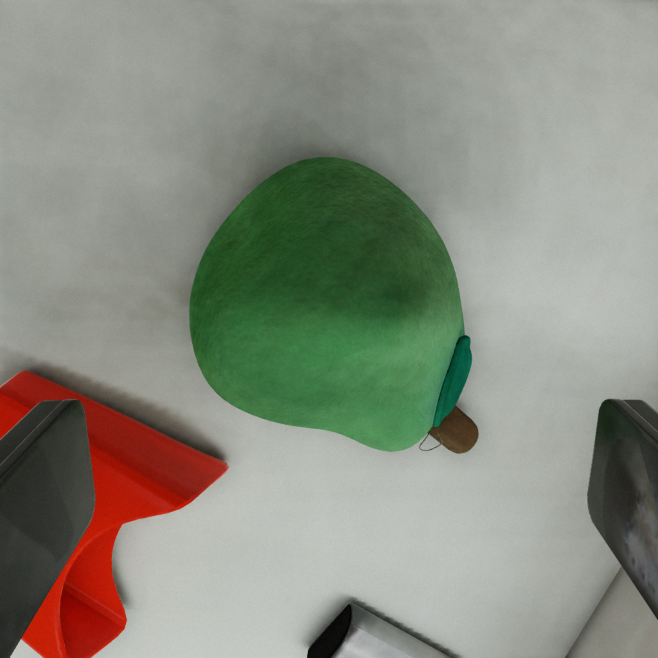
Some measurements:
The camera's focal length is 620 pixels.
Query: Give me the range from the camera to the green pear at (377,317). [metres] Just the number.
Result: 0.125
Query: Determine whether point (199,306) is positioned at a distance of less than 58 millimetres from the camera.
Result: no
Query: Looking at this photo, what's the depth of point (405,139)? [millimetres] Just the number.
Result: 169
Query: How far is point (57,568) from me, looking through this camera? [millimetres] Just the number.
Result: 89
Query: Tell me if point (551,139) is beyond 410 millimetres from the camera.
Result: no
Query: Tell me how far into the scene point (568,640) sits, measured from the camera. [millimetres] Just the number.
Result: 224
